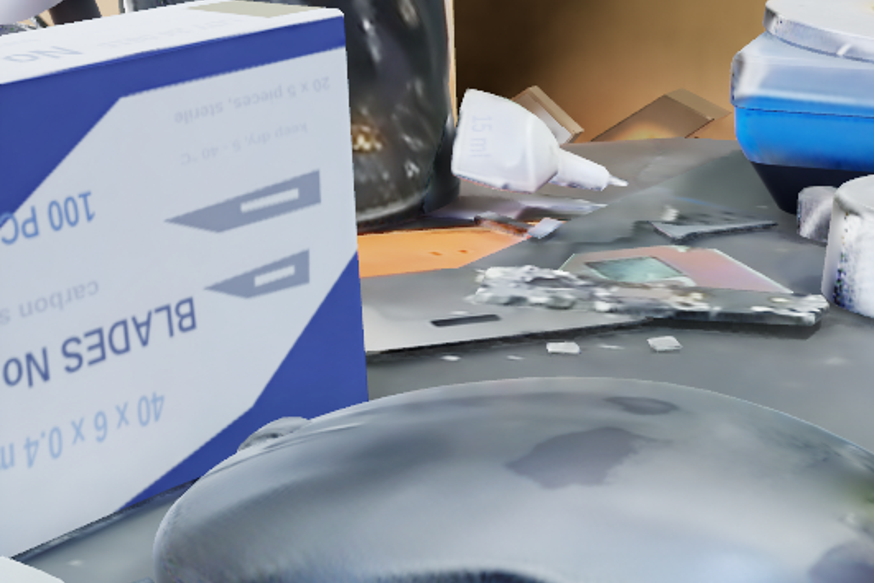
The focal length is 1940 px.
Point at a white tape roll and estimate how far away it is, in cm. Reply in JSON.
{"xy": [840, 25], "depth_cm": 46.6}
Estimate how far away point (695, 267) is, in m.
0.430
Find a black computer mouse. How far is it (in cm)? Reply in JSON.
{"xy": [570, 569], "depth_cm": 22.5}
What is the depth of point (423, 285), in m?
0.417
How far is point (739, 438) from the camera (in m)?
0.241
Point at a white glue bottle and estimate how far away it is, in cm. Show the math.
Location: (517, 152)
Edge pixels: (456, 130), (628, 182)
Size in pixels = sqrt((628 - 456)^2 + (182 - 130)^2) = 180 px
Actual size: about 4.7 cm
Distance = focal length * actual size / size in pixels = 1940 * 4.7 / 180 = 50.7 cm
